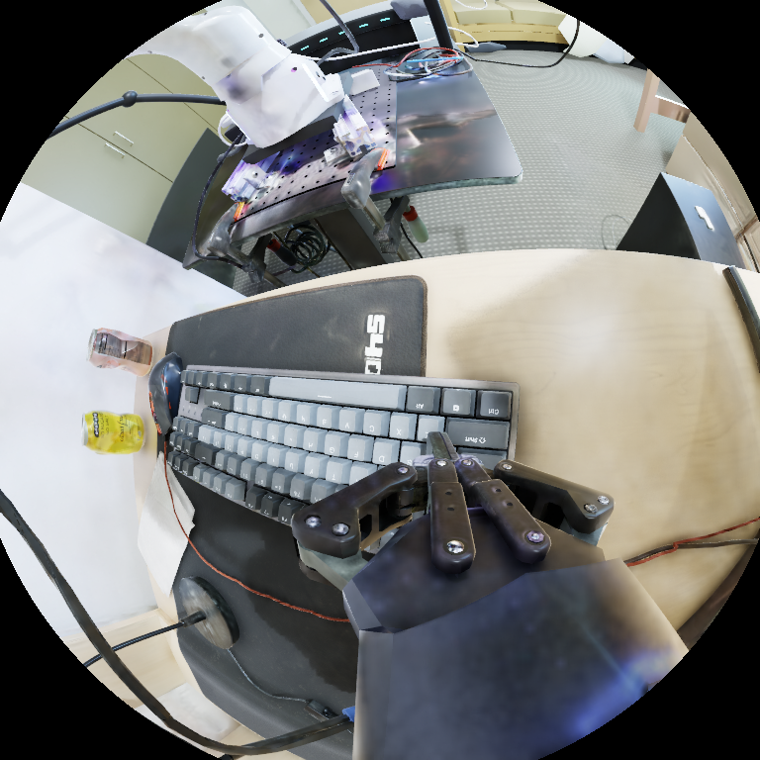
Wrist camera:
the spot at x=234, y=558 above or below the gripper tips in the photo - below
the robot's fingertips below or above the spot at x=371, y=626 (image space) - above
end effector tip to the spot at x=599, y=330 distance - 16cm
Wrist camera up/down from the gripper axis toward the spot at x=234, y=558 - down
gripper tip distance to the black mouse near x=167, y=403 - 34cm
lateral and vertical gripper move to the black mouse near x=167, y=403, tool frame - 32cm to the left, 2cm down
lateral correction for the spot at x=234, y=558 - left
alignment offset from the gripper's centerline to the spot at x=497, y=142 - 11cm to the right, 31cm up
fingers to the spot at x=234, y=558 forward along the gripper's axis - 4cm
